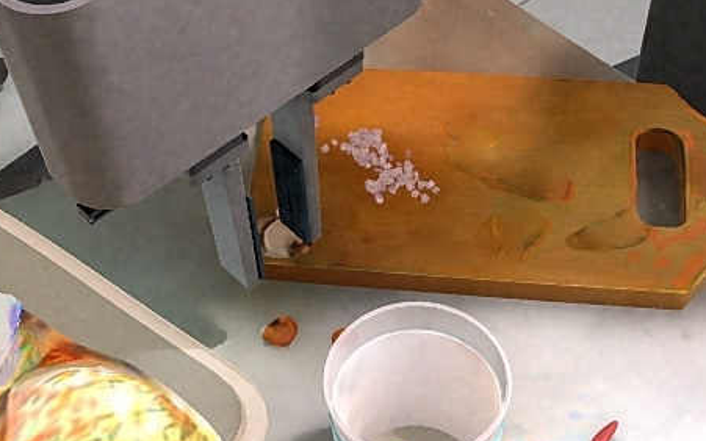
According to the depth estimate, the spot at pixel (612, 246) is 0.536 m from the camera.
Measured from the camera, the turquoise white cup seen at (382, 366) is 0.456 m away.
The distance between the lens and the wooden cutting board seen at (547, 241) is 0.539 m.
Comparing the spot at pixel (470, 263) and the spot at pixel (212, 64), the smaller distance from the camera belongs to the spot at pixel (212, 64).
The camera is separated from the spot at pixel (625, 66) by 1.534 m.
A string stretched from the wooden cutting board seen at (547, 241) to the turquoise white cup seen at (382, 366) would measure 0.124 m.
